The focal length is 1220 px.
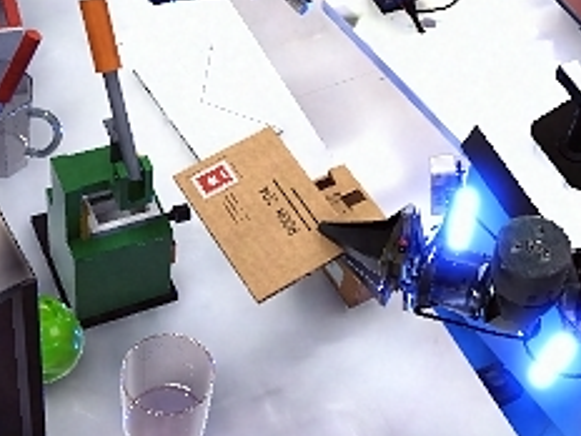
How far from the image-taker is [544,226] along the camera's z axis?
0.953 m

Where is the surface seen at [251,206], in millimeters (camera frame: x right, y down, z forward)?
(-33, -10, 1080)

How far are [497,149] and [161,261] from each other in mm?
427

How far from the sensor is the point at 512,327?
100.3cm

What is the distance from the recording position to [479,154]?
1346 mm

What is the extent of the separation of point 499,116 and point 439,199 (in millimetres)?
344

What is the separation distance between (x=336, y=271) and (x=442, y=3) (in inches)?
17.99

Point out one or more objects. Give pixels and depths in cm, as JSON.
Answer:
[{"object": "clear plastic container", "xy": [164, 407], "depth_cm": 111.9}, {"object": "green press machine", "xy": [121, 264], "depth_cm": 111.8}]

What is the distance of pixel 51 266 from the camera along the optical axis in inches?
47.03

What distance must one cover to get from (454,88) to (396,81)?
69 mm

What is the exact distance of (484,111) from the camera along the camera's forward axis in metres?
1.392

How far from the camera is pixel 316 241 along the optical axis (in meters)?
1.056

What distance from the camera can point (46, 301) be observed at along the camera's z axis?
1.095 meters

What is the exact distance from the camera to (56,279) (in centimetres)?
118.7

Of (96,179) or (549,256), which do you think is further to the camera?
(96,179)

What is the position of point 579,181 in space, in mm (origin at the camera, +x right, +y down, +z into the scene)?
(321, -40, 1327)
